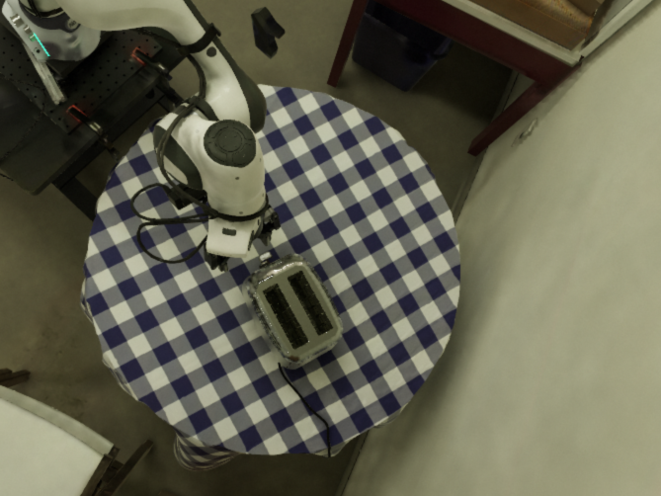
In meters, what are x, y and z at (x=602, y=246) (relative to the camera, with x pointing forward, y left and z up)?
(1.082, -0.508, 0.001)

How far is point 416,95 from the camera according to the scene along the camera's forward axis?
7.699 ft

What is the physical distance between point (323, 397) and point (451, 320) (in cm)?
36.7

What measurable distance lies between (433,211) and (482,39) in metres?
0.610

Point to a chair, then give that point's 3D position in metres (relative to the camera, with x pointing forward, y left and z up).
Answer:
(17,466), at (1.326, 0.776, -0.542)

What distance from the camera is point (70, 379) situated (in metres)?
1.907

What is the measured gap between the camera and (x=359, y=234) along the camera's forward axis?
1400 mm

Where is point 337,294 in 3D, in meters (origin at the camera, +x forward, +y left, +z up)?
(1.361, -0.016, -0.115)

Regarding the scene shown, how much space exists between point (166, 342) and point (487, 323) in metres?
0.786

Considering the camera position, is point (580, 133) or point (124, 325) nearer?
point (124, 325)

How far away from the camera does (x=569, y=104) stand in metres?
1.612

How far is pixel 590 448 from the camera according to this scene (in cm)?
83.7

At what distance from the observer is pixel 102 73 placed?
130.1 centimetres

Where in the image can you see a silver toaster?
[293, 303]

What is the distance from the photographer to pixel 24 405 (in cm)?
149.2

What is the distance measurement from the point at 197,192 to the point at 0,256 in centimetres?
144.0

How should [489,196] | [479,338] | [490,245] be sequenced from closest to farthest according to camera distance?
1. [479,338]
2. [490,245]
3. [489,196]

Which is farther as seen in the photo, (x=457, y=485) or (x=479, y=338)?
(x=479, y=338)

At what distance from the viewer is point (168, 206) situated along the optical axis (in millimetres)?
1337
